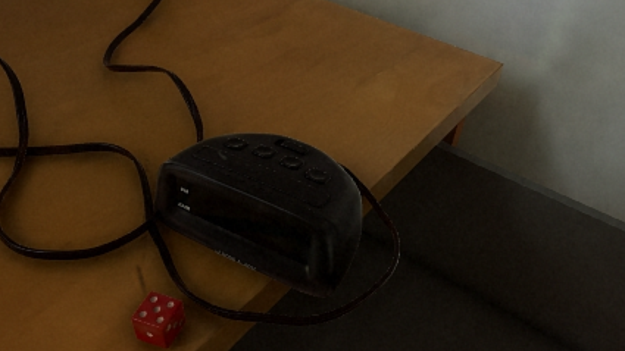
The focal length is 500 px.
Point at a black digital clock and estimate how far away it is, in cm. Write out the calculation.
Location: (280, 221)
Edges: (172, 157), (358, 243)
Size in the image = sqrt((358 - 172)^2 + (243 - 157)^2) = 205 px
Physical size ≈ 9.6 cm
Distance = focal length * physical size / size in the image = 500 * 9.6 / 205 = 23.4 cm
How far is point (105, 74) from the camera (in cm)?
36.1
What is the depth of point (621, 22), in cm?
42.1
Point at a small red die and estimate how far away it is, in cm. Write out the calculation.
Location: (147, 319)
Edges: (150, 343), (166, 295)
Size in the image = sqrt((166 - 150)^2 + (343 - 295)^2) = 51 px
Physical size ≈ 2.0 cm
Distance = focal length * physical size / size in the image = 500 * 2.0 / 51 = 19.6 cm
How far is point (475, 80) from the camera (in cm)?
40.3
